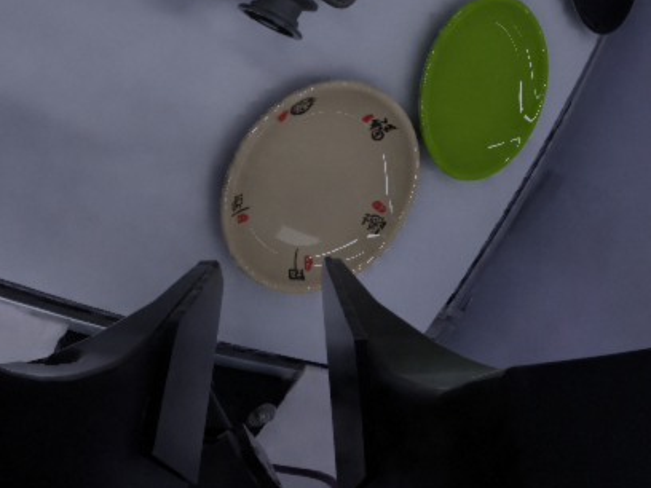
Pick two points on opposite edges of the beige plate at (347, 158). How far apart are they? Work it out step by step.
Real size: about 15.1 cm
Opposite edges: (269, 288), (371, 84)
Size in pixels = sqrt((371 - 269)^2 + (288 - 84)^2) = 228 px
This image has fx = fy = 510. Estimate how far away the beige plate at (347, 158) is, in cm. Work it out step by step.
Distance from the camera = focal length * real size / size in pixels = 510 * 15.1 / 228 = 33.8 cm
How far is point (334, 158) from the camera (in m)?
0.339
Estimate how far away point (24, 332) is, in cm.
29.1
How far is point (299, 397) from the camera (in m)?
0.430
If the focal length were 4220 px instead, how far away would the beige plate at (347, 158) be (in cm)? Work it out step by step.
Distance from the camera = focal length * real size / size in pixels = 4220 * 15.1 / 228 = 279.5 cm
